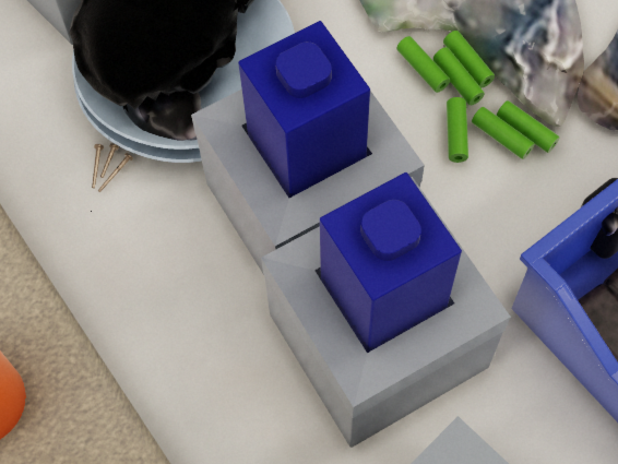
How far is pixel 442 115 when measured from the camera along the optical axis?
70.2 cm

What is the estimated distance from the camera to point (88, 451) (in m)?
0.57

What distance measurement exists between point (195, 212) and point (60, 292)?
0.09 metres

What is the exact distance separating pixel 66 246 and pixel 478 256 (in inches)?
9.62

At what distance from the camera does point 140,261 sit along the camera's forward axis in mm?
664

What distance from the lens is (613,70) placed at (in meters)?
0.70

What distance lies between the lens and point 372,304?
0.50m

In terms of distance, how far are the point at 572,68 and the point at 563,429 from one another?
0.23m

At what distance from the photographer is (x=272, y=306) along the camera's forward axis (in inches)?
24.47

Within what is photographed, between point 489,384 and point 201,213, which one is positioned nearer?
point 489,384

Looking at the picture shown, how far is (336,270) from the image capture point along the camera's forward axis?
533 millimetres

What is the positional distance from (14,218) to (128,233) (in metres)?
0.07

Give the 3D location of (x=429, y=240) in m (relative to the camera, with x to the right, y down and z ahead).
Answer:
(0.055, 0.004, 0.508)

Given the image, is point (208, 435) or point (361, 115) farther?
point (208, 435)

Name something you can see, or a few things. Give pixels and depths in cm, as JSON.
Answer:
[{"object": "grey block", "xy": [312, 330], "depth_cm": 55.8}, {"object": "green cylinder", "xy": [456, 108], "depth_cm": 68.9}]

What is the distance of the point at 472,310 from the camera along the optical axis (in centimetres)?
56.1

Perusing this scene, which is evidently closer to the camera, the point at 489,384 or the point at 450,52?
the point at 489,384

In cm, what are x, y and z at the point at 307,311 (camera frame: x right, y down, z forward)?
(-0.1, 4.0, 56.2)
